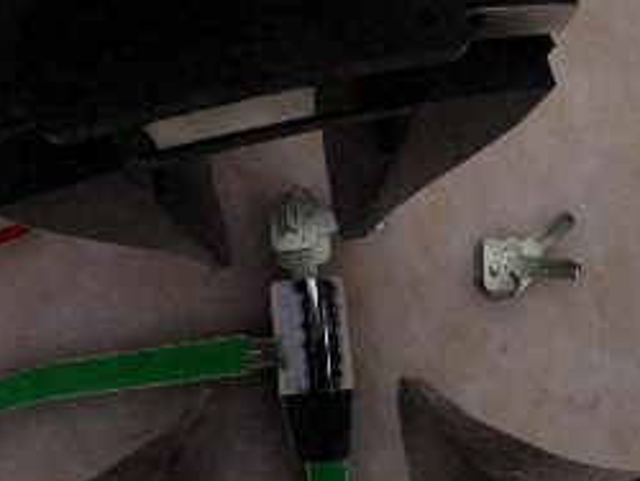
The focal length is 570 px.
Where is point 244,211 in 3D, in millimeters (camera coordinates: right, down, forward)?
(-26, -10, 193)

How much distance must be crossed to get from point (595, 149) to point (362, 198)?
13.6 cm

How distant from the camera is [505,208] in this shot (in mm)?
195

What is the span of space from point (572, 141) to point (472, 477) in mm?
162

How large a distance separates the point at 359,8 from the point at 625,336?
17.6 centimetres

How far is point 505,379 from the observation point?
18.2 centimetres

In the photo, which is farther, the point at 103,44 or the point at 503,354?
the point at 503,354

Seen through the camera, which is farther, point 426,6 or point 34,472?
point 34,472

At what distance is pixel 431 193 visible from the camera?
19.6 centimetres

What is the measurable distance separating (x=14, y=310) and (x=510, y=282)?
0.176m

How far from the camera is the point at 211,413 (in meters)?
0.118

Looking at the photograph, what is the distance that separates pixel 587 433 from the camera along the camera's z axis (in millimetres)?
178

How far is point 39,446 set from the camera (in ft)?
0.566

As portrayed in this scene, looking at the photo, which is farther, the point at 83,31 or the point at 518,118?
the point at 518,118

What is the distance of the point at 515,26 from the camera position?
69 millimetres

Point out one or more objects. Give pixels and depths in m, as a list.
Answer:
- keys (523, 262): 0.188 m
- small red padlock (14, 228): 0.185 m
- green cable lock (298, 318): 0.162 m

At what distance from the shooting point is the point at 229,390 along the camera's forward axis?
7.05 inches

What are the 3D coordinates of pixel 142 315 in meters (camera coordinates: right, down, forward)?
(-0.060, 0.025, 0.184)
